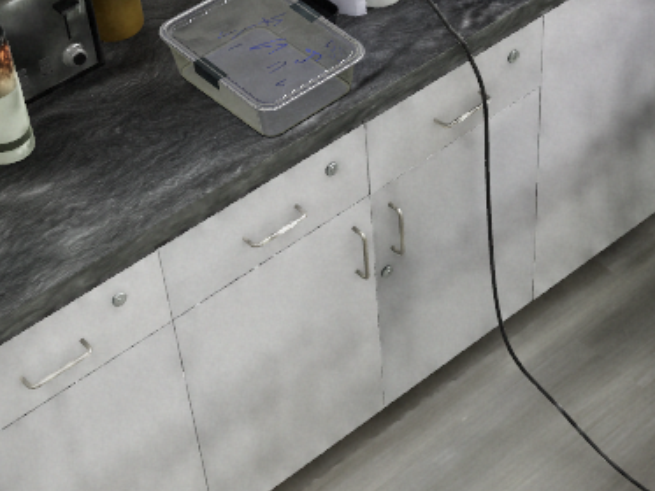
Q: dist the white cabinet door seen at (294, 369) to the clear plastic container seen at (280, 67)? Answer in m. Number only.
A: 0.58
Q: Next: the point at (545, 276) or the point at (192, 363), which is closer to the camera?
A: point at (192, 363)
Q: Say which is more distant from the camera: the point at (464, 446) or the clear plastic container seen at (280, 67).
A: point at (464, 446)
